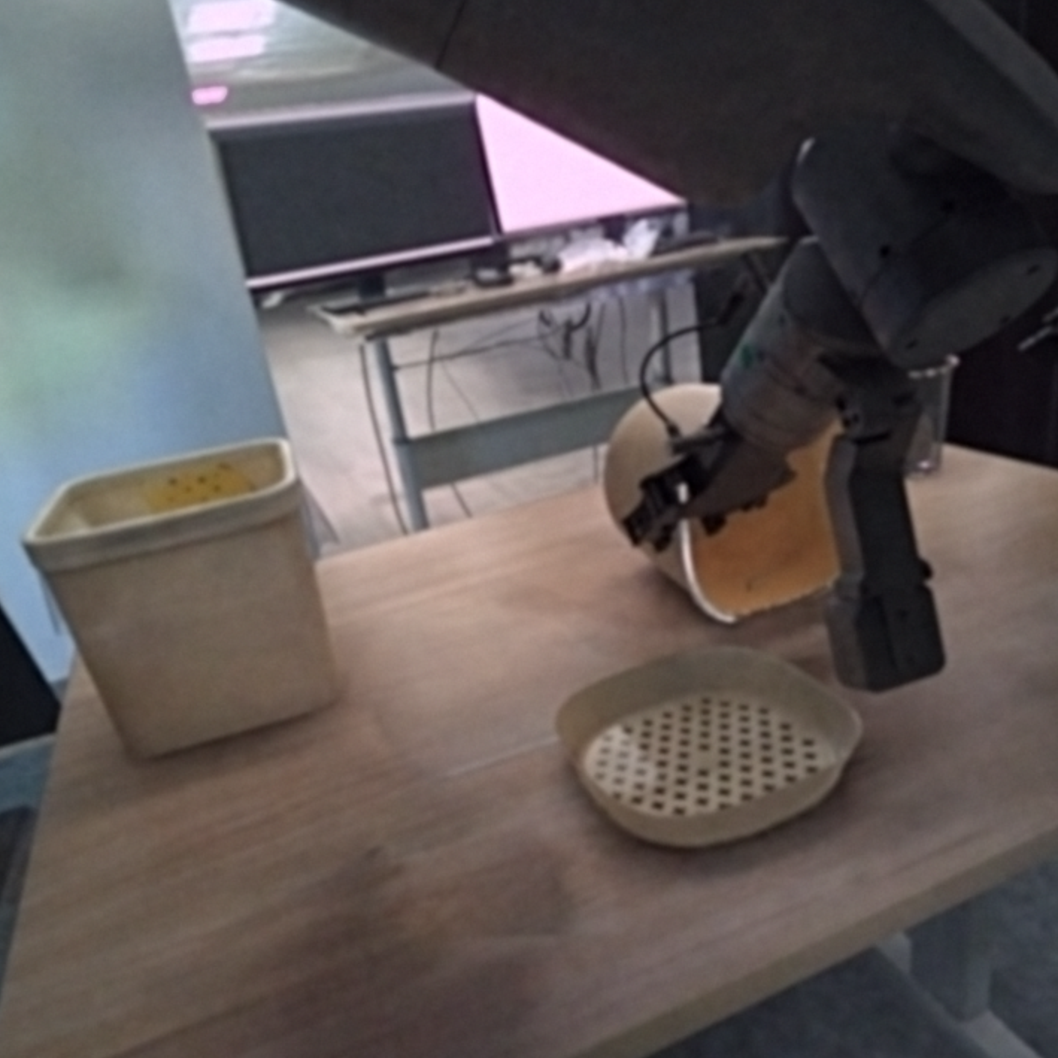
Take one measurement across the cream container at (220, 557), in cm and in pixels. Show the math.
True size ≈ 17.5 cm
Edge pixels: (50, 621), (328, 518)
Size in the image = √((328 − 50)² + (621 − 518)²) = 296 px
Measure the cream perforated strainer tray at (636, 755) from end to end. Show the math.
True size ≈ 13.8 cm
Edge pixels: (586, 790), (839, 695)
Size in the image = √((839 − 586)² + (790 − 695)²) = 270 px
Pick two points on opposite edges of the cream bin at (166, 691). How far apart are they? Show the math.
True size ≈ 14.0 cm
Edge pixels: (100, 697), (331, 633)
Size in the image = √((331 − 100)² + (697 − 633)²) = 240 px
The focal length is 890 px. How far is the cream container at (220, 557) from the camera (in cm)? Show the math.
Distance from the camera = focal length × true size ÷ size in the image = 890 × 17.5 ÷ 296 = 52.6 cm
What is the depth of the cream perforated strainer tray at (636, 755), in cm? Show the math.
Distance from the camera = focal length × true size ÷ size in the image = 890 × 13.8 ÷ 270 = 45.5 cm
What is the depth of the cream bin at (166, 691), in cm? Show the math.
Distance from the camera = focal length × true size ÷ size in the image = 890 × 14.0 ÷ 240 = 51.9 cm
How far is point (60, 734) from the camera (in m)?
0.595
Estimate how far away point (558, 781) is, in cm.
46.2
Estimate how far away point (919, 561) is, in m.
0.379
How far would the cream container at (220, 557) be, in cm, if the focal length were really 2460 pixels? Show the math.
Distance from the camera = focal length × true size ÷ size in the image = 2460 × 17.5 ÷ 296 = 145.4 cm
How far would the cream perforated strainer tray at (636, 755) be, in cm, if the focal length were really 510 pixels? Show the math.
Distance from the camera = focal length × true size ÷ size in the image = 510 × 13.8 ÷ 270 = 26.1 cm
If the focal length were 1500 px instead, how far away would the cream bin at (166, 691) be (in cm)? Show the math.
Distance from the camera = focal length × true size ÷ size in the image = 1500 × 14.0 ÷ 240 = 87.5 cm
